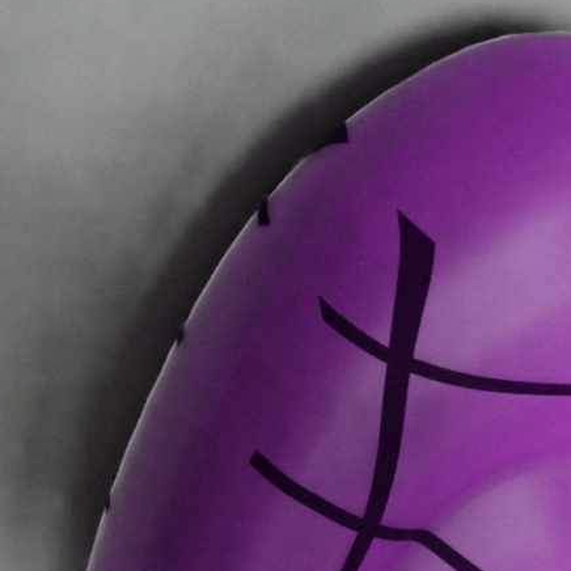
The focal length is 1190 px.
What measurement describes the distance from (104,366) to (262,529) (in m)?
0.053

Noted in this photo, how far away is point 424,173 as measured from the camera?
0.541 ft

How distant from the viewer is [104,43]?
7.52 inches

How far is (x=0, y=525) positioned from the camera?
0.731 ft

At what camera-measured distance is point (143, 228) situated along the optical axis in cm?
20.3

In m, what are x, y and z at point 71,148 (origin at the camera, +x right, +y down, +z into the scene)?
(-0.036, -0.023, 0.197)

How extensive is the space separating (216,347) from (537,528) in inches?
2.14

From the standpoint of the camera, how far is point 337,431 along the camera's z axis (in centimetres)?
16.8

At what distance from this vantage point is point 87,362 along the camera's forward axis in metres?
0.211

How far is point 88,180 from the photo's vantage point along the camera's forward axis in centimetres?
19.9

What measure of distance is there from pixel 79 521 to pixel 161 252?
56 mm

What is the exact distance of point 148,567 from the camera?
0.596 feet

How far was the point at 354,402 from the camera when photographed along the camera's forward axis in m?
0.167

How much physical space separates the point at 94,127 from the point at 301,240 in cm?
4.7

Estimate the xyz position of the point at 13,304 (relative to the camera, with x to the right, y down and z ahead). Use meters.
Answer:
(-0.048, 0.003, 0.207)

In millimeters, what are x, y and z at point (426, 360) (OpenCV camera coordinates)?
(19, 10, 166)
